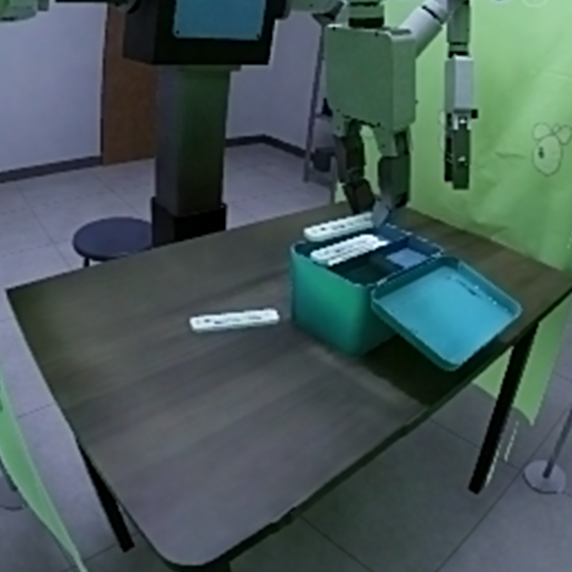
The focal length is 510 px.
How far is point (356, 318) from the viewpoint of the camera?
28.43 inches

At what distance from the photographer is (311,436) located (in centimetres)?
62.2

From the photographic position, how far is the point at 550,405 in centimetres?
170.3

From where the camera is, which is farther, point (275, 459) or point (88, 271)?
point (88, 271)

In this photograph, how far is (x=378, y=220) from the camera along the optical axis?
2.359ft

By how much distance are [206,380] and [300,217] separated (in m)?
0.629

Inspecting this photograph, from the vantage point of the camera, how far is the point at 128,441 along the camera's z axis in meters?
0.596

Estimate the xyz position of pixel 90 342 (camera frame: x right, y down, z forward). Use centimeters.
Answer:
(-30.5, 9.1, 75.6)

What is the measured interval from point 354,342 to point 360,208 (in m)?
0.200

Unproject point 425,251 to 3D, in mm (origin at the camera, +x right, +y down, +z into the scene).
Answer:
(237, -58, 846)

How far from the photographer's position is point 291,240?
1125 millimetres

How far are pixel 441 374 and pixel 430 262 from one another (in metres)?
0.176

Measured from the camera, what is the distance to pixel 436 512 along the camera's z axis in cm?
132.7

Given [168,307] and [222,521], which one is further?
[168,307]

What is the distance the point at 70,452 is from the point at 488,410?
1.417 meters

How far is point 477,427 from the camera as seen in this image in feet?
5.338
